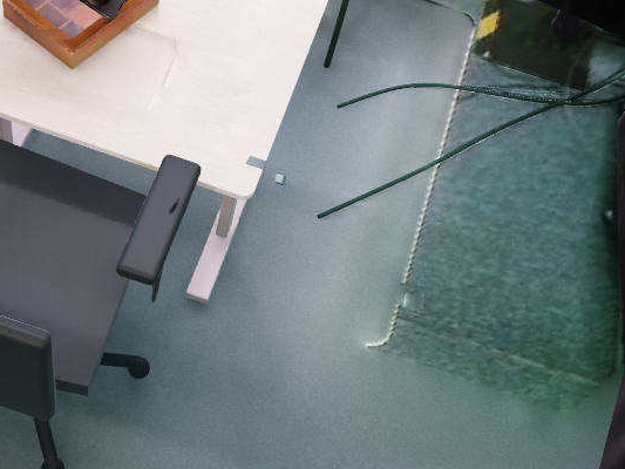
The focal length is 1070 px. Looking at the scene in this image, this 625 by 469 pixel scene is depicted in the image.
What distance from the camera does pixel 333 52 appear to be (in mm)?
3207

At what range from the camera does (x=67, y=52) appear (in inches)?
84.14

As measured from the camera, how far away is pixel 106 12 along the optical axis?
2.076 m

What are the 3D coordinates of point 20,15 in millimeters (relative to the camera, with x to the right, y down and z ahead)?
(-586, -439, 2162)

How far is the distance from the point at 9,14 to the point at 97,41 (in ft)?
0.614

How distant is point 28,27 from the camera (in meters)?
2.172

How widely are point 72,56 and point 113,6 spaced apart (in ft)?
0.464

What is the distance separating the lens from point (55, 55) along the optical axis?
217.7cm

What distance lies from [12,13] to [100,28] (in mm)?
184

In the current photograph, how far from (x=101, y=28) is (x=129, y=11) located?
0.083 m

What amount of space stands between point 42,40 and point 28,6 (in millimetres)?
72

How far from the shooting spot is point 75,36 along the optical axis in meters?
2.141

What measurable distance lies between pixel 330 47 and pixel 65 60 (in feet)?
3.876

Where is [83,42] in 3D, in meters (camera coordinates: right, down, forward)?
(-0.455, -0.382, 2.140)

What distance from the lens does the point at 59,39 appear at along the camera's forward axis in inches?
83.87

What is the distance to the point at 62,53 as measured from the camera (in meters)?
2.152

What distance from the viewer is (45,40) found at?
2.164m

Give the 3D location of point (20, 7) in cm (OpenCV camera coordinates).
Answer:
(-58.4, -45.4, 215.3)
